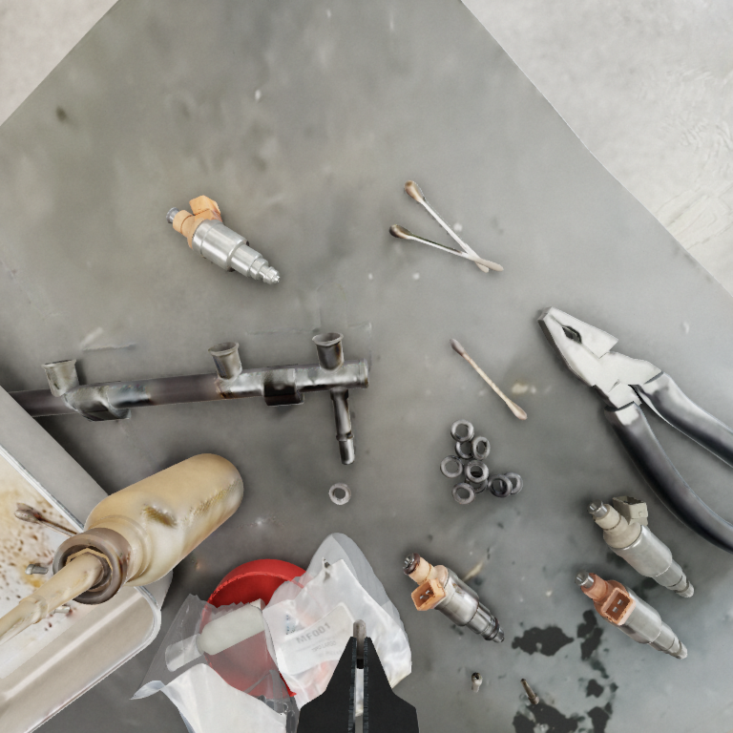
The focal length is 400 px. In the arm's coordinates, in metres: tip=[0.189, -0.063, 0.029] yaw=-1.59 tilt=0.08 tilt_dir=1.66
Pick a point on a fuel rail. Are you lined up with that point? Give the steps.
Fuel rail: at (216, 387)
Spot straight below the gripper: (377, 491)
Error right in the picture ≈ -0.098 m
Error up in the picture ≈ 0.072 m
Picture right, in the arm's axes = (cos(yaw), sin(yaw)) = (cos(-1.59), sin(-1.59)) = (-0.019, -1.000)
Picture up, in the arm's axes = (-sin(yaw), cos(yaw)) = (1.000, -0.019)
Move = error right × picture right + error up × picture up = -0.098 × (-0.019, -1.000) + 0.072 × (1.000, -0.019) = (0.074, 0.097) m
Target = tip + move = (0.189, -0.063) + (0.074, 0.097) = (0.263, 0.034) m
Distance to move = √(0.074² + 0.097²) = 0.122 m
Lined up (within 0.02 m)? 0.122 ≥ 0.02, so no
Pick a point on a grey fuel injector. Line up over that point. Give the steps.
Grey fuel injector: at (634, 530)
Spot straight below the gripper: (377, 491)
Error right in the picture ≈ 0.149 m
Error up in the picture ≈ -0.010 m
Picture right, in the arm's axes = (cos(yaw), sin(yaw)) = (cos(-1.59), sin(-1.59)) = (-0.019, -1.000)
Picture up, in the arm's axes = (-sin(yaw), cos(yaw)) = (1.000, -0.019)
Move = error right × picture right + error up × picture up = 0.149 × (-0.019, -1.000) + (-0.010) × (1.000, -0.019) = (-0.013, -0.149) m
Target = tip + move = (0.189, -0.063) + (-0.013, -0.149) = (0.176, -0.212) m
Distance to move = √((-0.013)² + (-0.149)²) = 0.150 m
Lined up before the move (within 0.02 m)? 0.150 ≥ 0.02, so no
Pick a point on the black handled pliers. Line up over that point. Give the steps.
Black handled pliers: at (681, 410)
Spot straight below the gripper: (377, 491)
Error right in the picture ≈ 0.173 m
Error up in the picture ≈ 0.059 m
Picture right, in the arm's axes = (cos(yaw), sin(yaw)) = (cos(-1.59), sin(-1.59)) = (-0.019, -1.000)
Picture up, in the arm's axes = (-sin(yaw), cos(yaw)) = (1.000, -0.019)
Move = error right × picture right + error up × picture up = 0.173 × (-0.019, -1.000) + 0.059 × (1.000, -0.019) = (0.056, -0.174) m
Target = tip + move = (0.189, -0.063) + (0.056, -0.174) = (0.245, -0.237) m
Distance to move = √(0.056² + (-0.174)²) = 0.183 m
Lined up before the move (within 0.02 m)? 0.183 ≥ 0.02, so no
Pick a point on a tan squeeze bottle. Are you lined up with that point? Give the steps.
Tan squeeze bottle: at (198, 499)
Spot straight below the gripper: (377, 491)
Error right in the picture ≈ -0.093 m
Error up in the picture ≈ 0.016 m
Picture right, in the arm's axes = (cos(yaw), sin(yaw)) = (cos(-1.59), sin(-1.59)) = (-0.019, -1.000)
Picture up, in the arm's axes = (-sin(yaw), cos(yaw)) = (1.000, -0.019)
Move = error right × picture right + error up × picture up = -0.093 × (-0.019, -1.000) + 0.016 × (1.000, -0.019) = (0.018, 0.093) m
Target = tip + move = (0.189, -0.063) + (0.018, 0.093) = (0.207, 0.030) m
Distance to move = √(0.018² + 0.093²) = 0.095 m
Lined up (within 0.02 m)? 0.095 ≥ 0.02, so no
